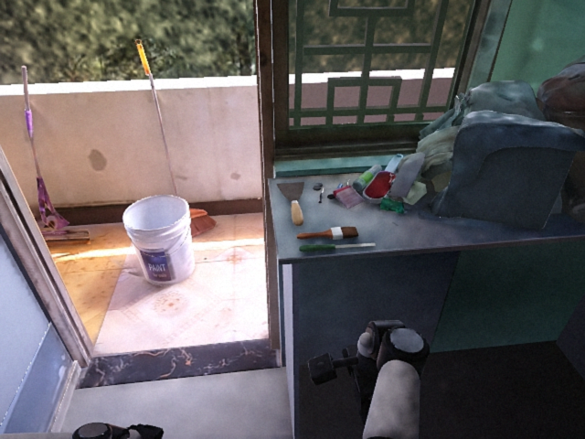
### Along the viewing direction, how far away is the broom handle located at [145, 63], in mm?
It's roughly 2017mm from the lens.

### Along the viewing direction, how far away is the pink sachet located at [350, 200], in mm?
It's roughly 1018mm from the lens.

### Along the viewing direction, how far away is the green packet located at [385, 203], in mm?
It's roughly 990mm from the lens.

### Along the viewing direction, how far away is the grey-blue slab located at [489, 148], in mm?
It's roughly 836mm from the lens.

### Along the viewing direction, how far away is the white bucket located at [149, 236], in mm?
It's roughly 1834mm from the lens.

### Along the viewing direction, how far away is the spot at pixel [404, 171], in mm?
It's roughly 1017mm from the lens.

